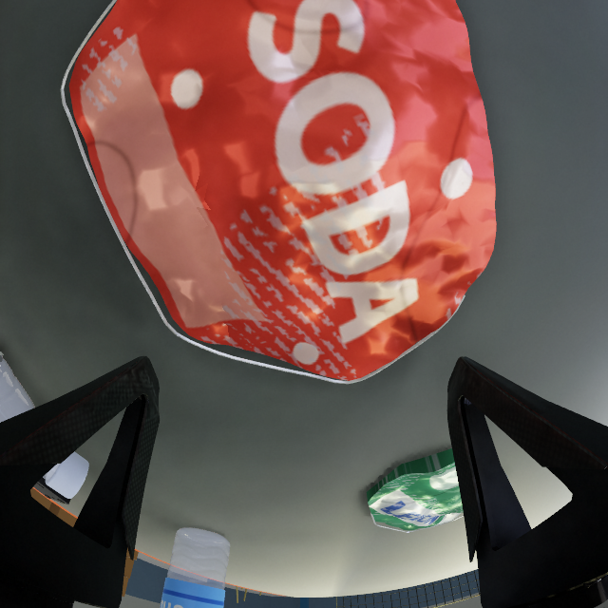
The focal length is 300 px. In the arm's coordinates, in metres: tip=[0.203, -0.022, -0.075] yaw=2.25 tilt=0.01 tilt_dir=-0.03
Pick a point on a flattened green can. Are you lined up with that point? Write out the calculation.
Flattened green can: at (406, 501)
Going straight down, the gripper lands at: (301, 357)
Offset right in the image ≈ 0.067 m
Offset up in the image ≈ -0.130 m
Image right, in the arm's axes = (cos(yaw), sin(yaw)) = (cos(2.25), sin(2.25)) = (-0.628, 0.778)
Image up, in the arm's axes = (-sin(yaw), cos(yaw)) = (-0.778, -0.628)
Move = offset right · image right + offset up · image up = 0.067 · (-0.628, 0.778) + (-0.130) · (-0.778, -0.628) = (0.059, 0.134) m
Goal = tip + move = (0.203, -0.022) + (0.059, 0.134) = (0.262, 0.112) m
Length of the move = √(0.059² + 0.134²) = 0.146 m
Lined up (within 0.02 m)? 0.146 ≥ 0.02, so no
